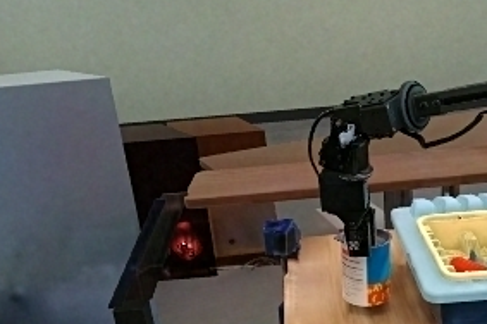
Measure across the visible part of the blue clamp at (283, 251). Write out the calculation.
Real size ≈ 8.0 cm
Edge pixels: (281, 220), (286, 273)
Apparent size = √((286 - 281)² + (273 - 220)²) = 53 px
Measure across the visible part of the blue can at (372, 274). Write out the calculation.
Real size ≈ 5.9 cm
Edge pixels: (342, 274), (390, 274)
Apparent size = 390 - 342 = 48 px
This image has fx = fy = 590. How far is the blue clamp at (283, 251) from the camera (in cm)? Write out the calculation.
Distance = focal length × real size / apparent size = 590 × 8.0 / 53 = 89.1 cm
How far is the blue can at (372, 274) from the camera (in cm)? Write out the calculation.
Distance = focal length × real size / apparent size = 590 × 5.9 / 48 = 72.5 cm
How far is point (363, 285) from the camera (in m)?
0.716
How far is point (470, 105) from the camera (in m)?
0.518
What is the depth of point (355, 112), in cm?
58.7
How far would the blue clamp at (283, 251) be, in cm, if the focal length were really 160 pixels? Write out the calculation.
Distance = focal length × real size / apparent size = 160 × 8.0 / 53 = 24.2 cm
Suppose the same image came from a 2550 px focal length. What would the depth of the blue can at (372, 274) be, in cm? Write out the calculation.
Distance = focal length × real size / apparent size = 2550 × 5.9 / 48 = 313.4 cm
